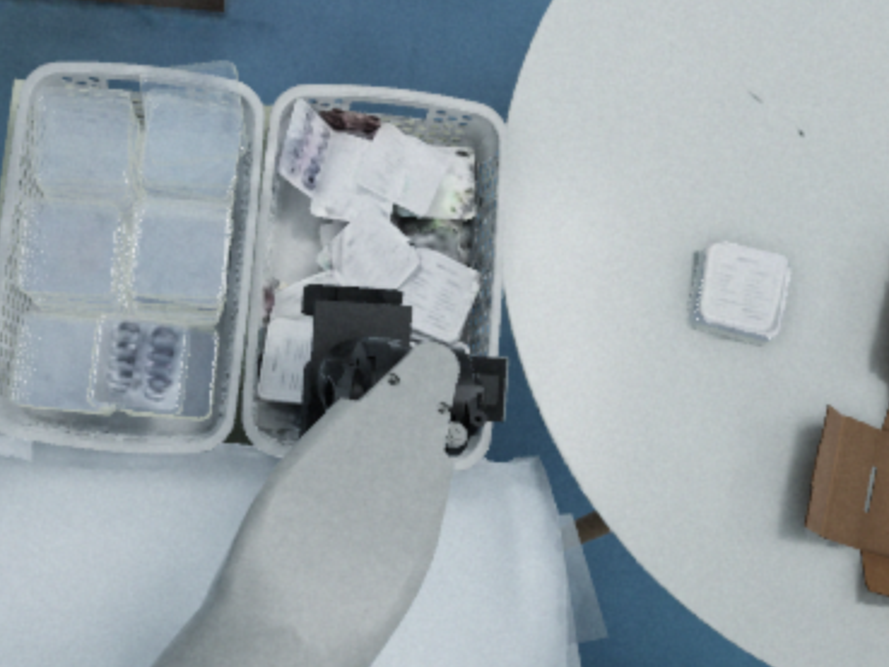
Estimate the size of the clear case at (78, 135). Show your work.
True size ≈ 7.3 cm
Endpoints: (33, 133), (130, 138)
Size in the image = √((130 - 33)² + (138 - 133)²) = 97 px
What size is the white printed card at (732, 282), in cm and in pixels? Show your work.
True size ≈ 6.5 cm
Endpoints: (704, 277), (782, 293)
Size in the image = √((782 - 704)² + (293 - 277)²) = 80 px
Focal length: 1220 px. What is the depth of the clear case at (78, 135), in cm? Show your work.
Depth = focal length × true size / size in the image = 1220 × 7.3 / 97 = 91.8 cm
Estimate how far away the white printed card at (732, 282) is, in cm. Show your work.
Depth = focal length × true size / size in the image = 1220 × 6.5 / 80 = 99.1 cm
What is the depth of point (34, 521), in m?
0.959
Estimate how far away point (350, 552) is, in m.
0.583
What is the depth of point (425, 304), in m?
0.981
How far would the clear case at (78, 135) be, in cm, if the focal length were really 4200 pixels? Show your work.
Depth = focal length × true size / size in the image = 4200 × 7.3 / 97 = 316.1 cm
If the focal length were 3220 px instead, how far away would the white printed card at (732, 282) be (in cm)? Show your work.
Depth = focal length × true size / size in the image = 3220 × 6.5 / 80 = 261.6 cm
